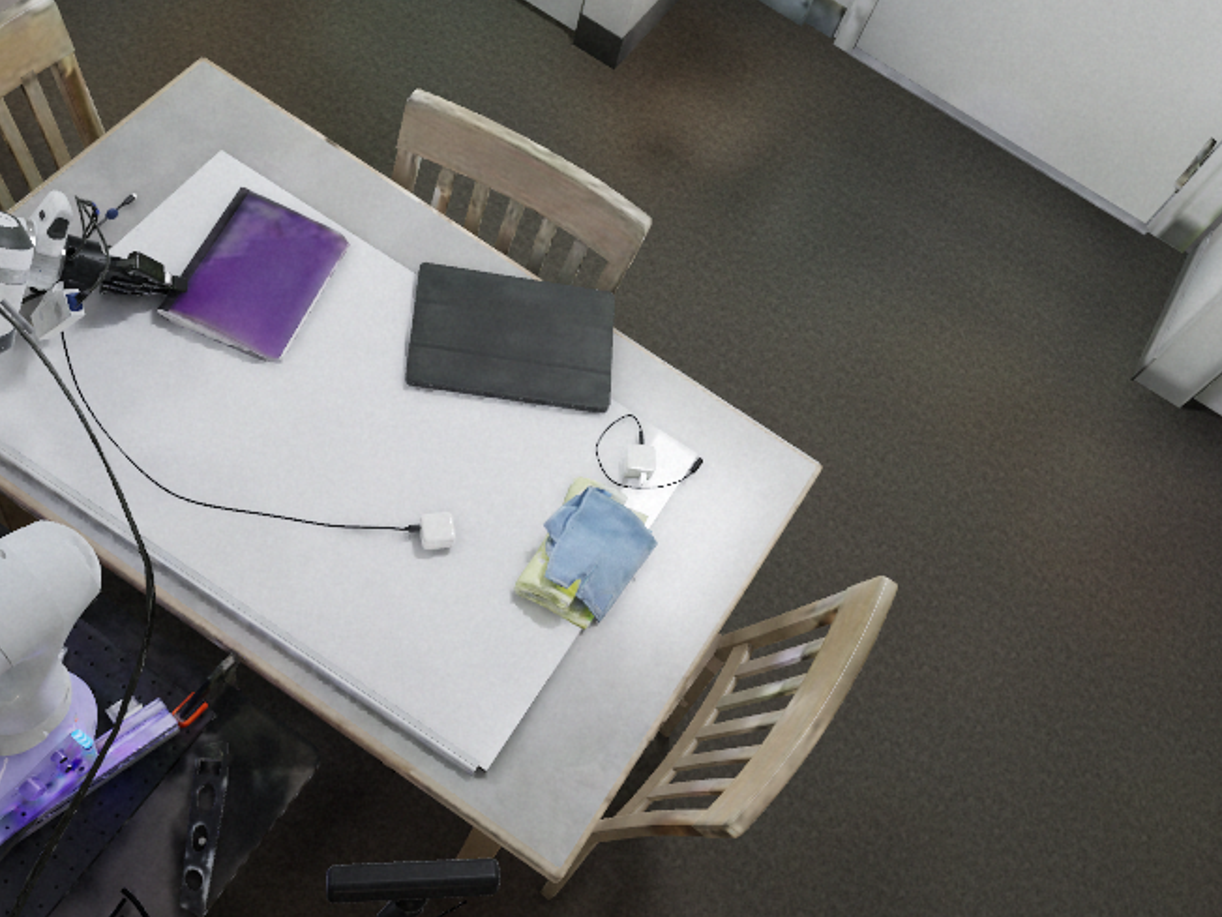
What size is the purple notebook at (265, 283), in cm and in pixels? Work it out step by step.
True size ≈ 18.8 cm
Endpoints: (200, 245), (310, 309)
Size in the image = √((310 − 200)² + (309 − 245)²) = 127 px
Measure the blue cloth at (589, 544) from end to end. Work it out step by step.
True size ≈ 14.5 cm
Endpoints: (553, 513), (630, 579)
Size in the image = √((630 − 553)² + (579 − 513)²) = 101 px
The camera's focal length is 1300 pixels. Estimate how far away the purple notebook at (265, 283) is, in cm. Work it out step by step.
Distance = focal length × true size / size in the image = 1300 × 18.8 / 127 = 192.4 cm
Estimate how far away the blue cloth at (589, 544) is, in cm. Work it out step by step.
Distance = focal length × true size / size in the image = 1300 × 14.5 / 101 = 186.6 cm
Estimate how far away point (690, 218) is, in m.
3.193
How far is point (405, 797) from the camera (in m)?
2.403
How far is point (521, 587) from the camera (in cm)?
179.1
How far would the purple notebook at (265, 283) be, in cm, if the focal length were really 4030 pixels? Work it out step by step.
Distance = focal length × true size / size in the image = 4030 × 18.8 / 127 = 596.6 cm
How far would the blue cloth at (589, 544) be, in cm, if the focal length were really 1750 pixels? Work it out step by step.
Distance = focal length × true size / size in the image = 1750 × 14.5 / 101 = 251.2 cm
